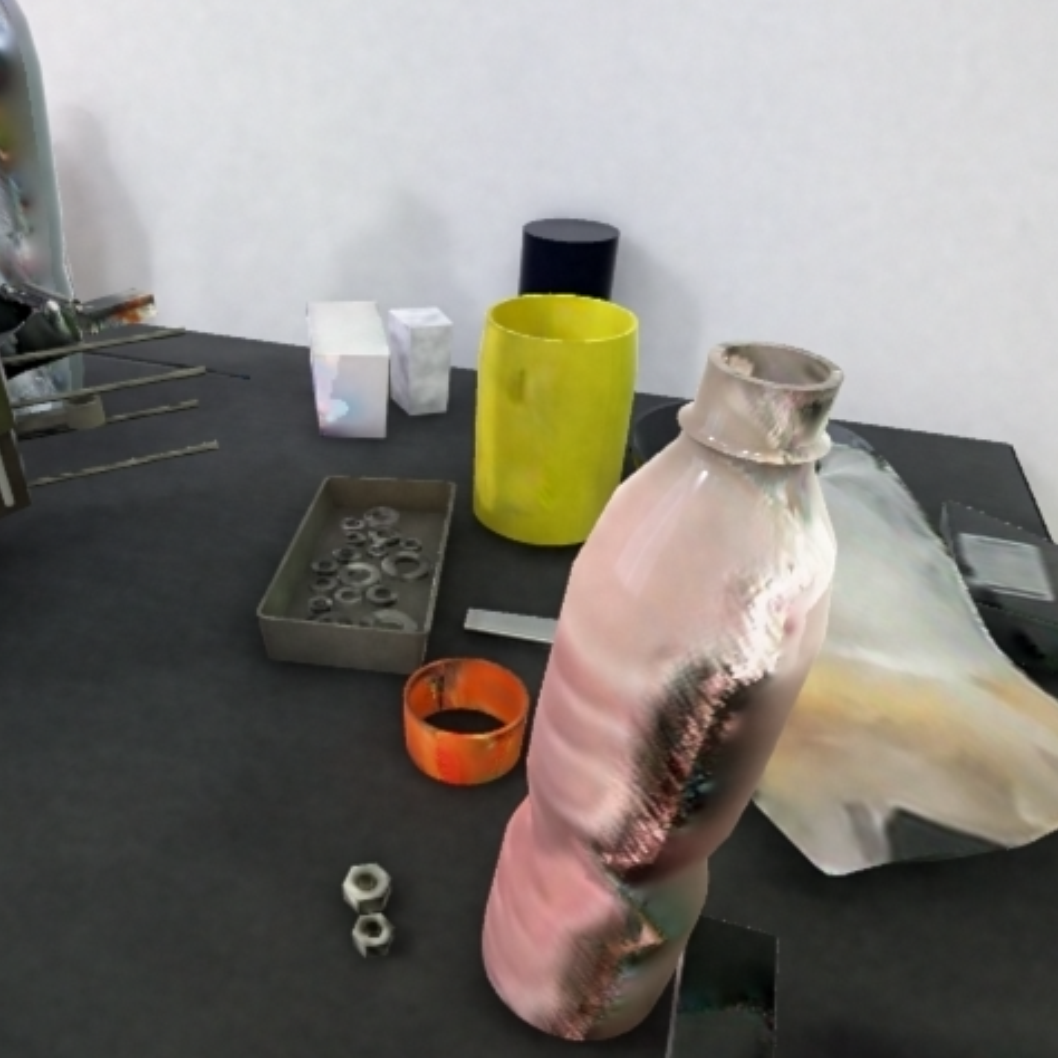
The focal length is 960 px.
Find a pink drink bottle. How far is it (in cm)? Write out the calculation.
Pixel: (661, 641)
Edge pixels: (556, 636), (778, 737)
Apparent size = sqrt((778 - 556)^2 + (737 - 636)^2) = 244 px
True size: about 5.6 cm
Distance = focal length * true size / apparent size = 960 * 5.6 / 244 = 22.0 cm
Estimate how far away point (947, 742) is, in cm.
33.4
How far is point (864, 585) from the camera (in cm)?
36.9
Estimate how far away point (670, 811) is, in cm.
22.8
